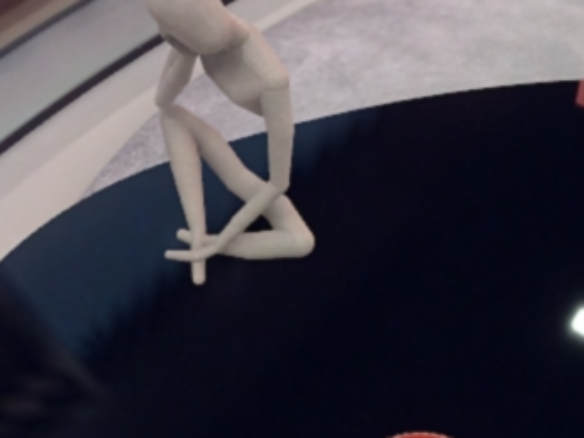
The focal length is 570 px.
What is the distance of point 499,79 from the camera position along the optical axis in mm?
1176

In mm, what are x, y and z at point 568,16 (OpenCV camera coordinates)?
(724, -555, 1329)

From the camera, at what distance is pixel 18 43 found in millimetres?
1257

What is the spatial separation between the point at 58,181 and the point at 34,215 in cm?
10.2

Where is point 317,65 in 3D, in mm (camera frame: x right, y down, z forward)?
(53, -366, 1325)

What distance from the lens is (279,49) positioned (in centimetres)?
140.8

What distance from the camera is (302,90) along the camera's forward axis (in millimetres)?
1262

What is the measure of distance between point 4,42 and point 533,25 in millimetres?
1343

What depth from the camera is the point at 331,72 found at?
1.293 meters

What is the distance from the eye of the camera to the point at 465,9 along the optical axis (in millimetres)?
1414

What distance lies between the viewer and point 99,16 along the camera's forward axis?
54.55 inches

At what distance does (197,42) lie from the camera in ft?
1.081

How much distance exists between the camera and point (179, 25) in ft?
1.047

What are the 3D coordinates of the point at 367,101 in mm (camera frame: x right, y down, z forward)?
(157, -254, 1194)
